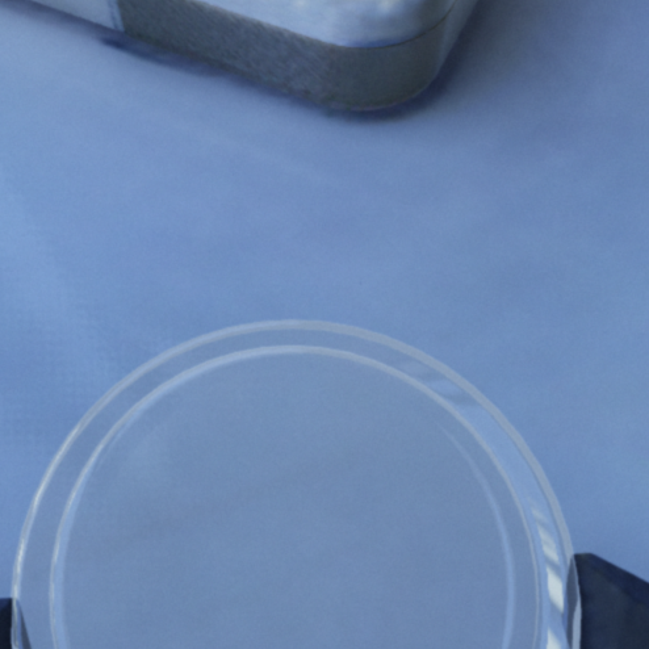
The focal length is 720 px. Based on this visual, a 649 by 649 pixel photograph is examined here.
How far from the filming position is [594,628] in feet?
0.339

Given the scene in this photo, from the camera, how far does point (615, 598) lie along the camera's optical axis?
9.6 cm

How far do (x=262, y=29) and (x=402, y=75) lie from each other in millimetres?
47

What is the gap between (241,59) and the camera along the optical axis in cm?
24.5

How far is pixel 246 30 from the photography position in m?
0.234

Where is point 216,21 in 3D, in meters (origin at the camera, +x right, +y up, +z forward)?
(-0.036, 0.097, 0.236)

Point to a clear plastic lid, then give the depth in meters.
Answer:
(252, 583), 0.102 meters

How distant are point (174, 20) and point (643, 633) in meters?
0.226

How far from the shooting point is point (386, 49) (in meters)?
0.225

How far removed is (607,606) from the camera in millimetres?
99

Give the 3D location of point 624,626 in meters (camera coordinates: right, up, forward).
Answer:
(0.039, -0.039, 0.094)

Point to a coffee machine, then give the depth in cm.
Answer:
(327, 25), 22.1 cm

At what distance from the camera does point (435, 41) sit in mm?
235

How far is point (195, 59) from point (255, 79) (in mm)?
24

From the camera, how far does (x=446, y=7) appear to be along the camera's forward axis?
0.230 m
